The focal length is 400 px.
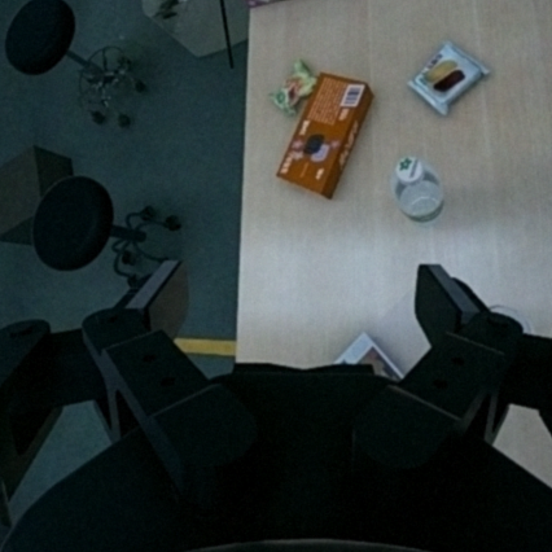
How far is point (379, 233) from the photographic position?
66.4 cm

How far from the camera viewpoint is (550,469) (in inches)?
22.01

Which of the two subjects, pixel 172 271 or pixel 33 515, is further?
pixel 172 271

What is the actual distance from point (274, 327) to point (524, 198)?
0.461 metres

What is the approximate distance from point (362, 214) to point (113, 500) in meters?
0.653

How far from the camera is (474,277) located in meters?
0.600

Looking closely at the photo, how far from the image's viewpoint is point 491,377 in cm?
8.1

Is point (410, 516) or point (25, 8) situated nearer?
point (410, 516)

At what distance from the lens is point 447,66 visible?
593mm

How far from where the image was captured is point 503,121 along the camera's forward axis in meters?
0.583

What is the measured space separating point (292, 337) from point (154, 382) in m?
0.652

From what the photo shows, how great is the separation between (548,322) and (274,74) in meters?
0.653

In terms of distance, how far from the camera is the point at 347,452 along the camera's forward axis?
0.070 metres

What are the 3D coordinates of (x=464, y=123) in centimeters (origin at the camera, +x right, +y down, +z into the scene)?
(31.6, -25.8, 60.8)

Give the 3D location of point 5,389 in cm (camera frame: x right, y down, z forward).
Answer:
(-5.4, 2.1, 9.0)

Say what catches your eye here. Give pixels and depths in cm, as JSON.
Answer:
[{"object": "stool", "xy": [27, 38], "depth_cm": 140.3}, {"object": "clear water bottle", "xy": [423, 214], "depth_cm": 52.0}, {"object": "white packaged snack cake", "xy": [456, 77], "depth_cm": 58.6}, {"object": "closed orange box", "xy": [340, 123], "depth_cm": 64.7}, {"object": "small green snack bag", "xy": [289, 96], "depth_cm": 72.2}]

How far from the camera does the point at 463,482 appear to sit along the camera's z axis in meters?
0.066
